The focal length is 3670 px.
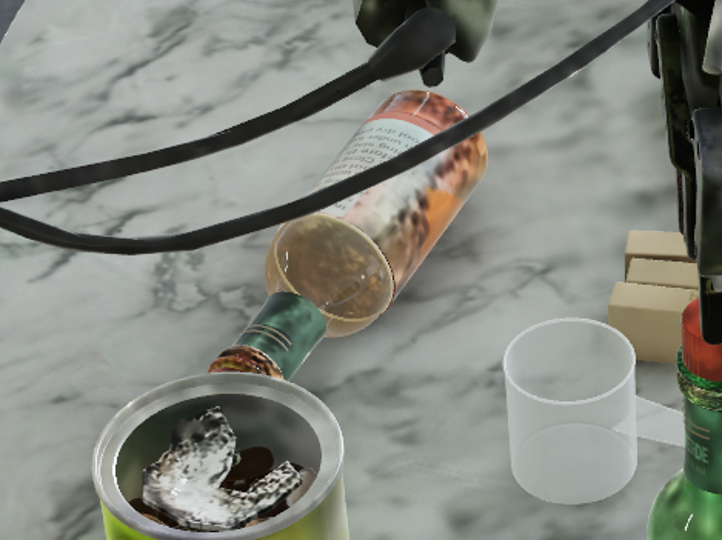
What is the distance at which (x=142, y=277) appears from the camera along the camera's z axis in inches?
55.41

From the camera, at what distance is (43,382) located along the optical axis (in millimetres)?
1363

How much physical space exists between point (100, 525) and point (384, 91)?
0.889 feet

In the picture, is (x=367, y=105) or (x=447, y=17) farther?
(x=367, y=105)

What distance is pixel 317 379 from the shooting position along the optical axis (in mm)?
1353

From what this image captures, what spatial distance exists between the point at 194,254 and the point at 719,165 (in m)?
0.479

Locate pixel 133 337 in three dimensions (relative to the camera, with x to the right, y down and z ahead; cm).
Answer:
(-8.6, 2.5, 138.0)

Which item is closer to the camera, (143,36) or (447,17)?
(447,17)

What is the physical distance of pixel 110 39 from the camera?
153.4 centimetres

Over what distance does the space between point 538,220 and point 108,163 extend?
0.530 m

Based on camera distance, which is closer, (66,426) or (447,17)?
(447,17)

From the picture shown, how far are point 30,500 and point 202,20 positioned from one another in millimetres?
299

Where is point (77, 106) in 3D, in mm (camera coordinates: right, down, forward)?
(-116, -67, 1498)

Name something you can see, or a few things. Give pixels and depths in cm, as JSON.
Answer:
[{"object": "white measuring scoop", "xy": [559, 370], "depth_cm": 130.7}]

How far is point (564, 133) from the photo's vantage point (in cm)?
146.0

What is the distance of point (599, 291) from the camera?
1.381 metres

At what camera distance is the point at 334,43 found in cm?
151.9

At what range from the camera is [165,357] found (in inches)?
53.91
